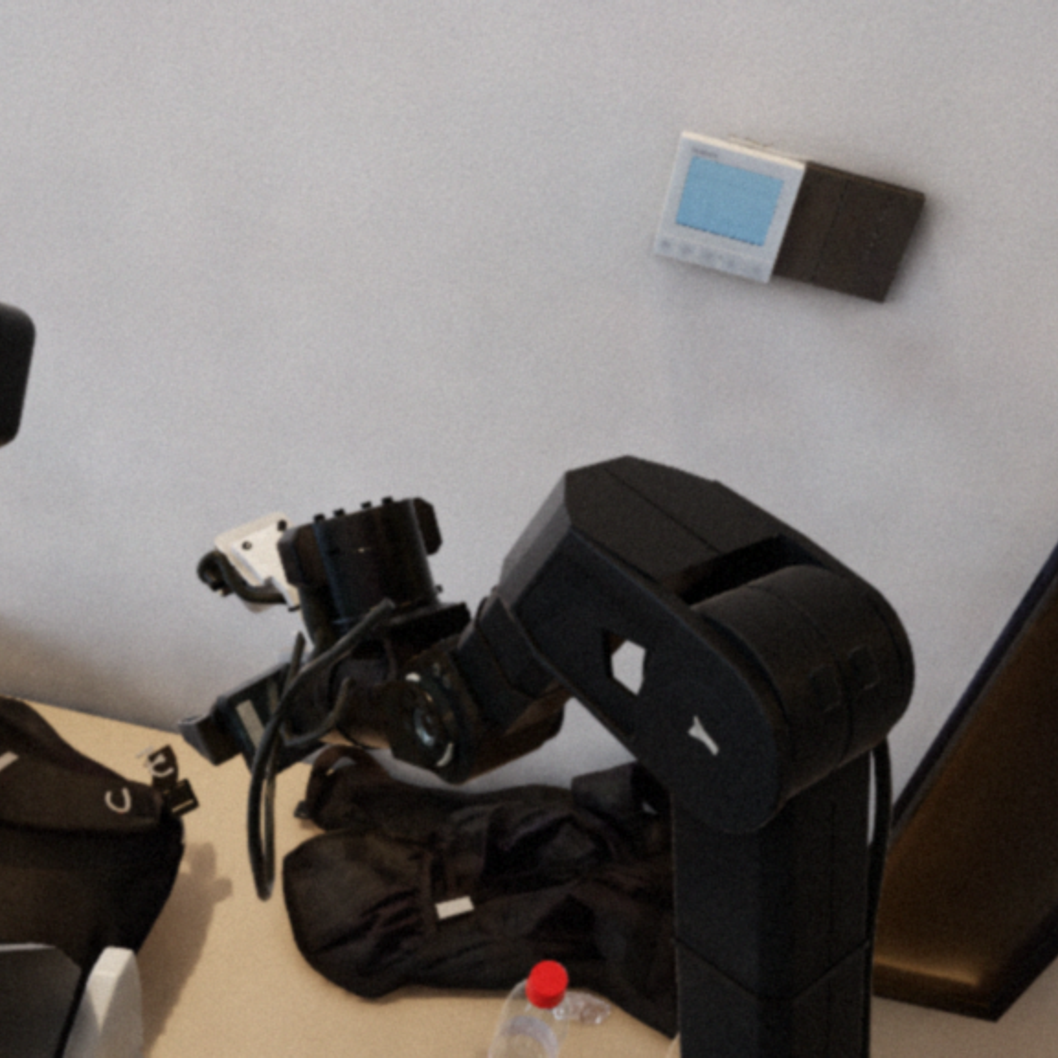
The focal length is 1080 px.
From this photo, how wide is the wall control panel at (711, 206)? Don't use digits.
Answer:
Eight centimetres.
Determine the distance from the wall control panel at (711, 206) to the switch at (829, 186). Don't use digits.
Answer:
Eight centimetres.
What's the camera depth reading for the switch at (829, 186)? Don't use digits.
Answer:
Seventy-four centimetres.
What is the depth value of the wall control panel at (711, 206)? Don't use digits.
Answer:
Seventy-five centimetres.
